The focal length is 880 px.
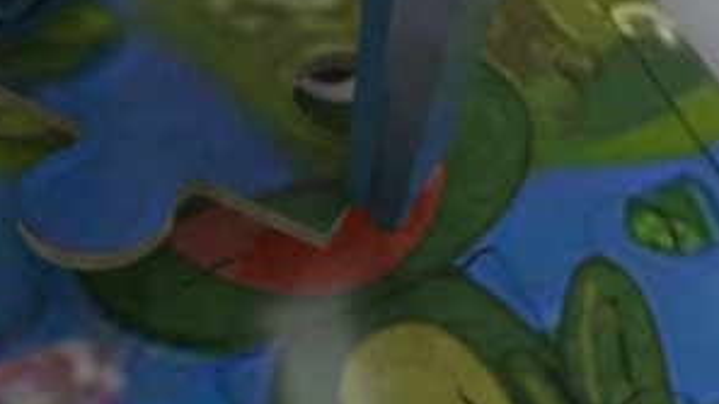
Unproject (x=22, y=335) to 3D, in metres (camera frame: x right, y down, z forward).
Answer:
(-0.041, 0.017, 0.118)

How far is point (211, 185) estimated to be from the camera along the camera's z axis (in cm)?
9.5

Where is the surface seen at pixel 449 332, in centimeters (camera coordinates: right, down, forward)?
(1.2, 1.8, 11.9)

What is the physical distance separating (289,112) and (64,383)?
0.140ft

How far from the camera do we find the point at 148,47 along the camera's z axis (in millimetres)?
107

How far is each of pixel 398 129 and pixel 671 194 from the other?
0.069 metres

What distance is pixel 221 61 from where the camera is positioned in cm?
10.7

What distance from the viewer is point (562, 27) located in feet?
0.486

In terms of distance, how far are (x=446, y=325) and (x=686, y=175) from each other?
0.048 metres

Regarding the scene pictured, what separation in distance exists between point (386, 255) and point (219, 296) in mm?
23

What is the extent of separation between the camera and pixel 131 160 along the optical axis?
95mm

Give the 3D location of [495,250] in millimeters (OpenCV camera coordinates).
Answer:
(20, 7, 126)

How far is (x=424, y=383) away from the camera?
4.55 inches

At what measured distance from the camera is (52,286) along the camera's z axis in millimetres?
119

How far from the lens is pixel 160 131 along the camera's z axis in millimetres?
99

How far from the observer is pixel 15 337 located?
11.8 centimetres
